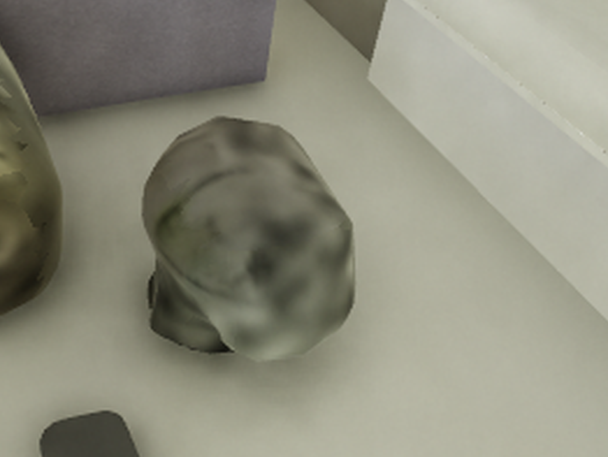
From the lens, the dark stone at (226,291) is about 0.15 m away.
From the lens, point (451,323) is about 0.20 m away.
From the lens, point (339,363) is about 0.18 m away.
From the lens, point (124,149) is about 0.24 m away.
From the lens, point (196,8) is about 0.25 m away.
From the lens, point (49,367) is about 0.17 m away.
